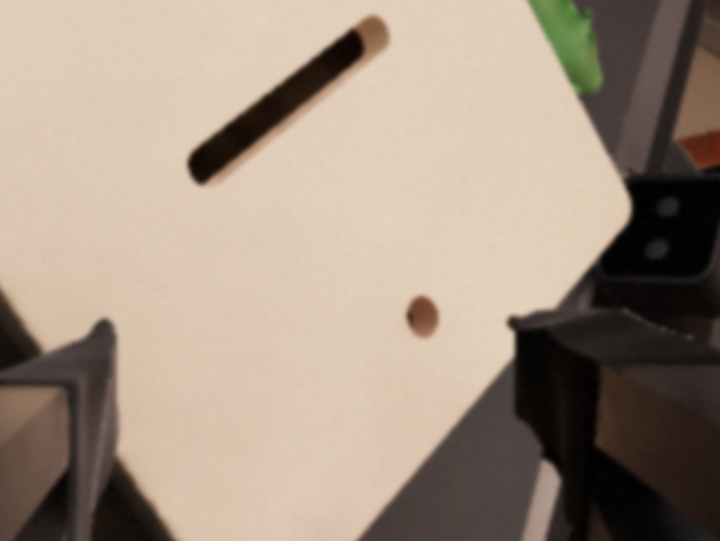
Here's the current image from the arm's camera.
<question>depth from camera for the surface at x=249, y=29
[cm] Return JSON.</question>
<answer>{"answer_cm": 22.2}</answer>
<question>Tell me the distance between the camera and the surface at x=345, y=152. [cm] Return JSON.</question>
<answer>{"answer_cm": 23.5}</answer>
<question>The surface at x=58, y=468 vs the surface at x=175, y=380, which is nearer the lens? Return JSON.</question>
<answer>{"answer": "surface at x=58, y=468"}</answer>
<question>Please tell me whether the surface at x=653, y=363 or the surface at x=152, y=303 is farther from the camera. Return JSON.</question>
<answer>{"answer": "surface at x=152, y=303"}</answer>
